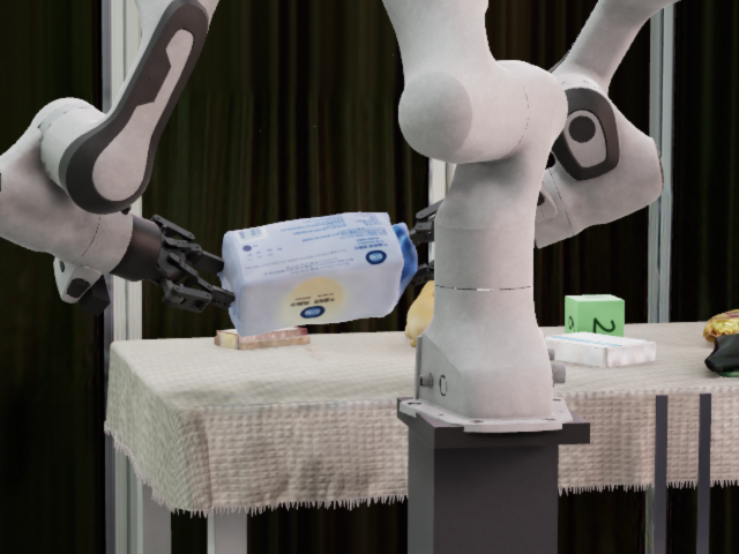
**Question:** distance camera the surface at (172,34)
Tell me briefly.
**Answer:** Roughly 2.73 m from the viewpoint.

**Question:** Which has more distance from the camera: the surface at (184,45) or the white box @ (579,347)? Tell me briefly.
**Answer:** Farther: the white box @ (579,347)

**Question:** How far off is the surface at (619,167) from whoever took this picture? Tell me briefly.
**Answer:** Close to 2.98 m.

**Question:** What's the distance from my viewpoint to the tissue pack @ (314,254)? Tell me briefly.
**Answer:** Maybe 2.96 m.

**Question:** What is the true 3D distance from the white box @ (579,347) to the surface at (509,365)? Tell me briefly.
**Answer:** Somewhere around 0.58 m.

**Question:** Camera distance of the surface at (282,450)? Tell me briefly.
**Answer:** Estimated at 2.89 m.

